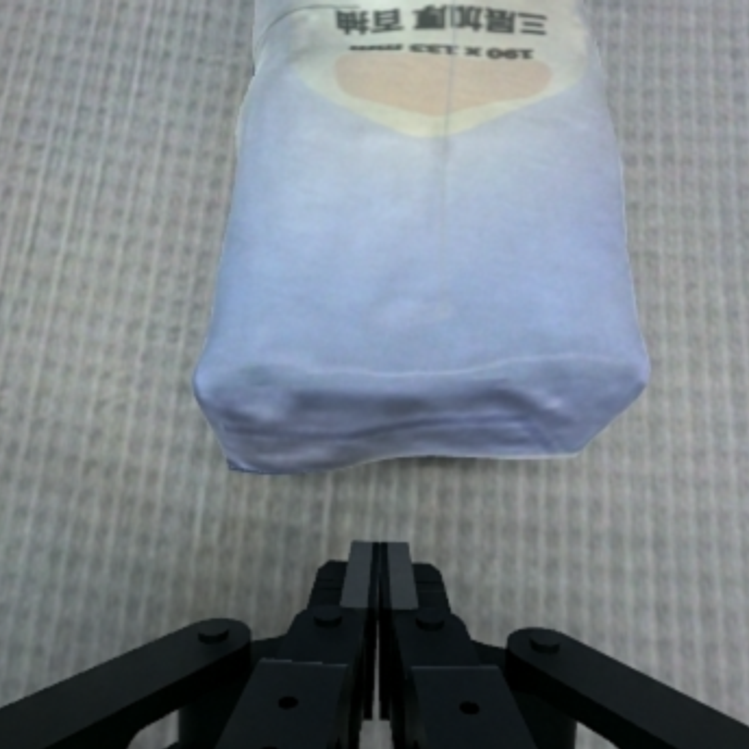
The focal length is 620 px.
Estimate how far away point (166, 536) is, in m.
0.227
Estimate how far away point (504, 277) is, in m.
0.145
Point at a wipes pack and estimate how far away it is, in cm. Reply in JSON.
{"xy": [414, 314], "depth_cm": 14.4}
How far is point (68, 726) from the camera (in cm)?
7.8
